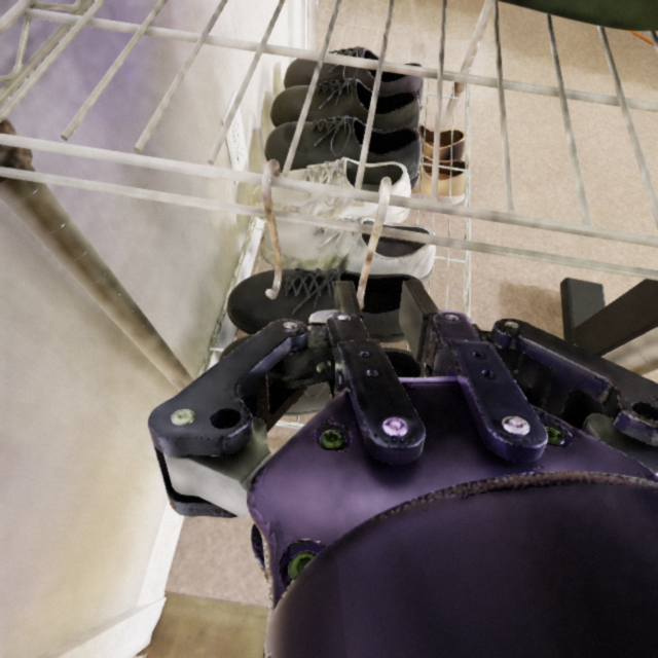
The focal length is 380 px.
### Looking at this photo, what's the depth of the wire rack at (17, 172)? Reply in plain English.
Relative to the camera, the wire rack at (17, 172) sits at a depth of 16.8 cm.

### Farther one, point (390, 173) or the hook at (382, 208)? Reply in plain English.
When point (390, 173) and the hook at (382, 208) are compared by camera distance, the farther is point (390, 173).

### Find out if point (273, 429) is farther than 100 cm from the camera
Yes or no?
no

### Checking: how far is point (221, 314) from my camera right now? Reply in plain English.
Looking through the camera, point (221, 314) is about 60.6 cm away.

